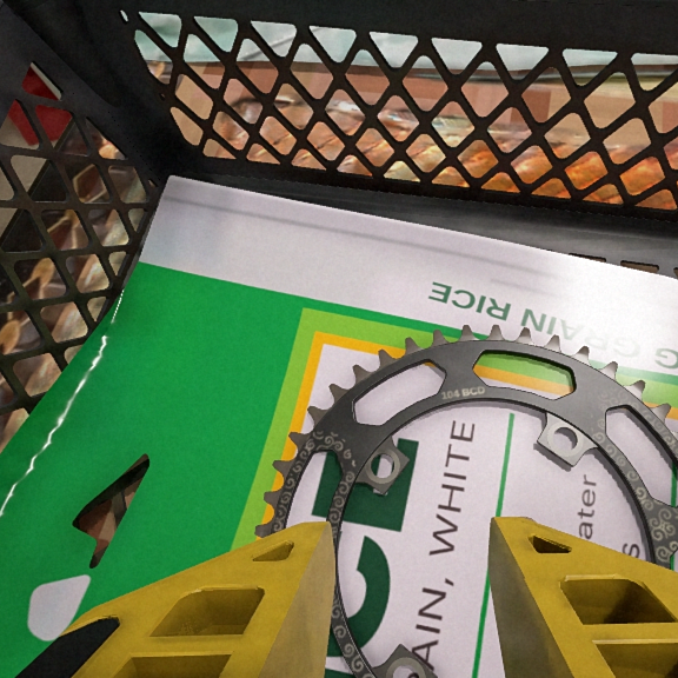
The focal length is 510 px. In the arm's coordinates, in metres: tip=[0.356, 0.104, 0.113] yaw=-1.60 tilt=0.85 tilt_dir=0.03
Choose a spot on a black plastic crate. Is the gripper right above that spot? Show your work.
Black plastic crate: pixel (87, 86)
Going straight down, the gripper lands at: (431, 545)
Offset right in the picture ≈ -0.130 m
Offset up in the picture ≈ 0.175 m
Picture right, in the arm's axes = (cos(yaw), sin(yaw)) = (cos(-1.60), sin(-1.60)) = (-0.029, -1.000)
Picture up, in the arm's axes = (-sin(yaw), cos(yaw)) = (1.000, -0.029)
Move = offset right * picture right + offset up * picture up = -0.130 * (-0.029, -1.000) + 0.175 * (1.000, -0.029) = (0.179, 0.125) m
New position = tip + move = (0.356, 0.104) + (0.179, 0.125) = (0.535, 0.229) m
Length of the move = sqrt(0.179^2 + 0.125^2) = 0.218 m
Lined up (within 0.02 m)? 0.218 >= 0.02, so no
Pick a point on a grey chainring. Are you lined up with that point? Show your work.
Grey chainring: pixel (459, 380)
Going straight down, the gripper lands at: (431, 545)
Offset right in the picture ≈ 0.014 m
Offset up in the picture ≈ 0.060 m
Picture right, in the arm's axes = (cos(yaw), sin(yaw)) = (cos(-1.60), sin(-1.60)) = (-0.029, -1.000)
Picture up, in the arm's axes = (-sin(yaw), cos(yaw)) = (1.000, -0.029)
Move = offset right * picture right + offset up * picture up = 0.014 * (-0.029, -1.000) + 0.060 * (1.000, -0.029) = (0.060, -0.016) m
New position = tip + move = (0.356, 0.104) + (0.060, -0.016) = (0.416, 0.088) m
Length of the move = sqrt(0.060^2 + (-0.016)^2) = 0.062 m
Lined up (within 0.02 m)? 0.062 >= 0.02, so no
